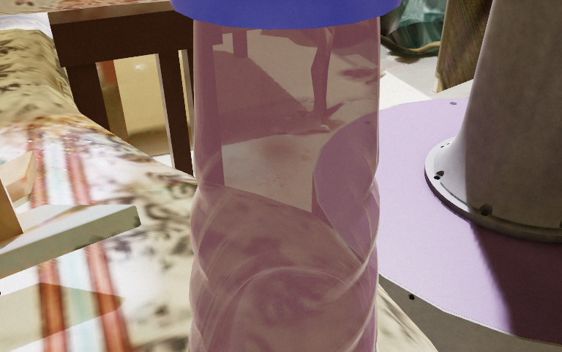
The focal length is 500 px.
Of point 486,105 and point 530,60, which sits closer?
point 530,60

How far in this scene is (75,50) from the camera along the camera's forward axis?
1.926ft

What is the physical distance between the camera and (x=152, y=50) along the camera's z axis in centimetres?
62.4

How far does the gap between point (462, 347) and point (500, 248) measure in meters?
0.129

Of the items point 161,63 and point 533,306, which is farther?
point 161,63

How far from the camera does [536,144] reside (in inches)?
22.00

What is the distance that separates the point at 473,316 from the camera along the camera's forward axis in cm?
48.2

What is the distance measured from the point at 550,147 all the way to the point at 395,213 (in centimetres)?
18.7

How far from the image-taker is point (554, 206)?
1.896 ft

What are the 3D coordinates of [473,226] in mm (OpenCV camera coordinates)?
(229, 61, 598)

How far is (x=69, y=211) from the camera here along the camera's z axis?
0.279 meters

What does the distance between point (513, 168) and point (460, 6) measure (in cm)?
96.3

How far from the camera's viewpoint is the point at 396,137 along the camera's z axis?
2.589 feet

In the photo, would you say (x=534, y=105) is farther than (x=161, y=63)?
No

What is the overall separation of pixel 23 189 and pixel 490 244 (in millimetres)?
477

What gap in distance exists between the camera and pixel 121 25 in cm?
59.5

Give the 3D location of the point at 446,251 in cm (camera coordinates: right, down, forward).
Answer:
(18.5, 8.4, 56.2)
